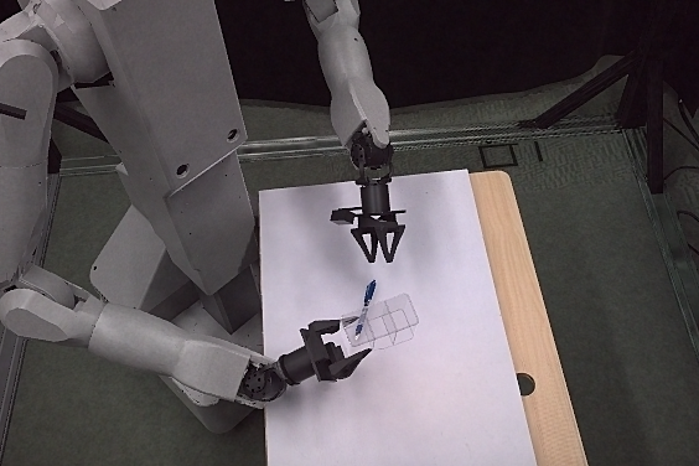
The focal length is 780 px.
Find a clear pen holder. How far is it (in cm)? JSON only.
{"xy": [389, 317], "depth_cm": 134.5}
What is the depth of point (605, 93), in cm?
285.9
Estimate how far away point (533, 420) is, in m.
1.499
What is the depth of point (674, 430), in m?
2.125
